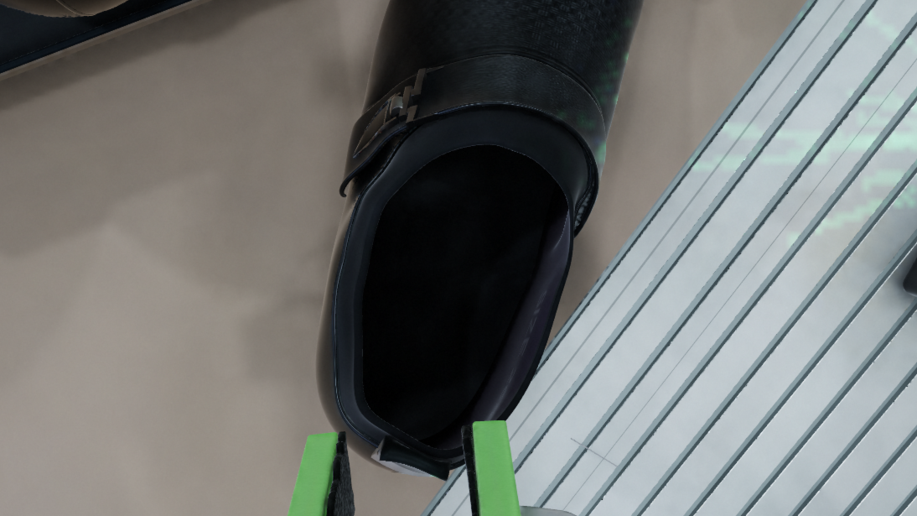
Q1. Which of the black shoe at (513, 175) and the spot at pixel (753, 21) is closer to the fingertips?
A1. the black shoe at (513, 175)

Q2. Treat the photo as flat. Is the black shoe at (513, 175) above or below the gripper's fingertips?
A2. above

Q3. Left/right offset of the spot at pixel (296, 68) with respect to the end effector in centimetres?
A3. 5.1 centimeters left

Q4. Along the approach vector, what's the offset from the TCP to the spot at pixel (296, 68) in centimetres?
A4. around 17.8 centimeters

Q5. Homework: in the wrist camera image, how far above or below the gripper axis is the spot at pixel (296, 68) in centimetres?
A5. 6.6 centimeters up

